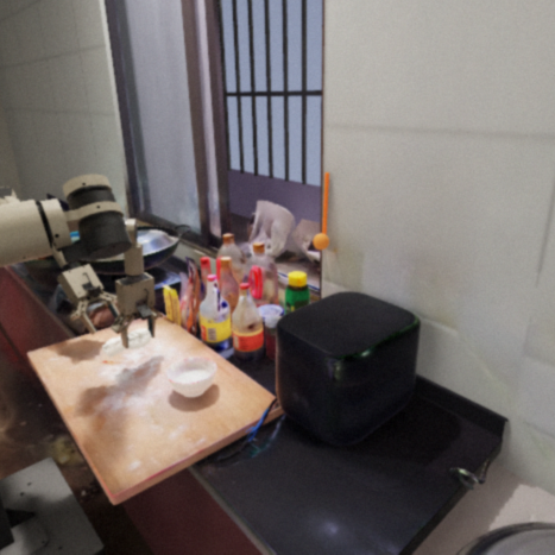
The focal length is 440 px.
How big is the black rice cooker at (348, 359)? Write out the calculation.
Real size: about 36.8 cm
Edges: (348, 291), (348, 445)
Apparent size = 445 - 291 = 154 px
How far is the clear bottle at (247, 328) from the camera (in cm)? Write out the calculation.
Real size: about 20.8 cm
Edges: (245, 290), (249, 362)
Apparent size = sqrt((249 - 245)^2 + (362 - 290)^2) = 72 px
Distance from the camera = focal length * real size / apparent size = 440 * 20.8 / 72 = 127.1 cm
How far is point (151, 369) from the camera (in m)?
1.174
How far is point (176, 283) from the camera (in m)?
1.551
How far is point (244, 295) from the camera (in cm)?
120.7
